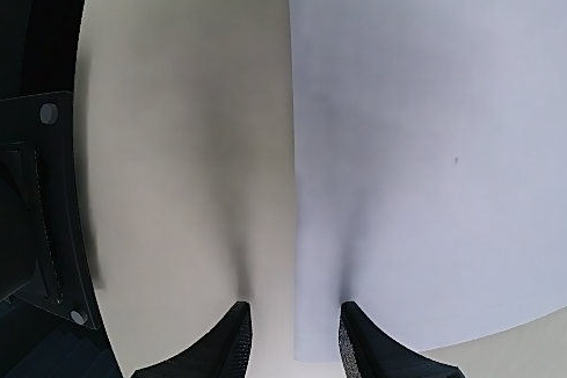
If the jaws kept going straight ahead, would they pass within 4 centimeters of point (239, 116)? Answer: No.
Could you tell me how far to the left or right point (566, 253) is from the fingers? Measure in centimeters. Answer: Right 17.3 centimeters.
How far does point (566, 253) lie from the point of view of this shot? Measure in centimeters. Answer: 12.4 centimeters.
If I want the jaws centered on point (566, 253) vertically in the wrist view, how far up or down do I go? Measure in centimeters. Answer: Up 1.5 centimeters.
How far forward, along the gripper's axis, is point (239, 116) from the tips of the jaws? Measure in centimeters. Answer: 1.1 centimeters.
